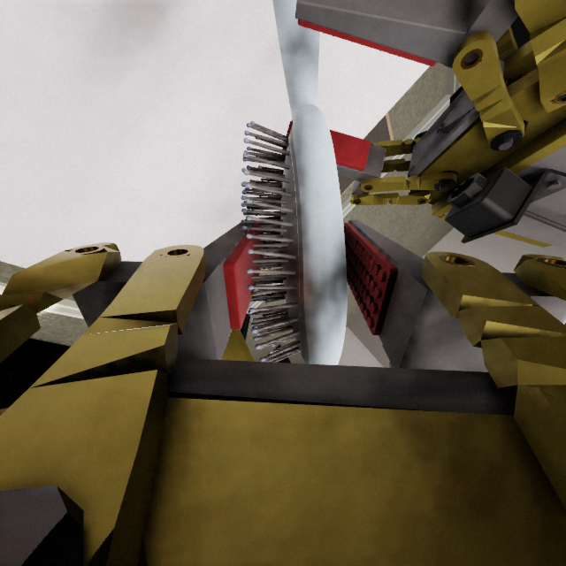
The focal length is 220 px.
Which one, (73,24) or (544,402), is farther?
(73,24)

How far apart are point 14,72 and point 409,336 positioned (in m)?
0.306

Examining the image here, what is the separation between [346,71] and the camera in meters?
0.269

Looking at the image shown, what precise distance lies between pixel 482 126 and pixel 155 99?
25.9 centimetres

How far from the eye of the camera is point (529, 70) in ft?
0.299

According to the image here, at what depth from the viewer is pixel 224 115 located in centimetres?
23.8

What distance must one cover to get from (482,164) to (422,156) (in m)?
0.030

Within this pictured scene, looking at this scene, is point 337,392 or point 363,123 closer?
point 337,392

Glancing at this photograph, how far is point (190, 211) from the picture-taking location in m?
0.284

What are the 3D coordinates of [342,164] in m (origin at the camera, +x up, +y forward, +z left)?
(0.080, 0.147, -0.040)

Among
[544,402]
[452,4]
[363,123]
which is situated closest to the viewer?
[544,402]

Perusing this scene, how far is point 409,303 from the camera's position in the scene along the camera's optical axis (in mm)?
48

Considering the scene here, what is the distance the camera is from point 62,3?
6.09 inches

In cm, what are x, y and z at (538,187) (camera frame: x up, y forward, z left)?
(4.5, 10.2, -12.0)

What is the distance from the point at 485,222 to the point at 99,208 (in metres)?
0.330

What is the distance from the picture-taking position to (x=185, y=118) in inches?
8.83

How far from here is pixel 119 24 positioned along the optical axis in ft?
0.561

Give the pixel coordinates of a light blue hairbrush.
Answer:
(306, 169)
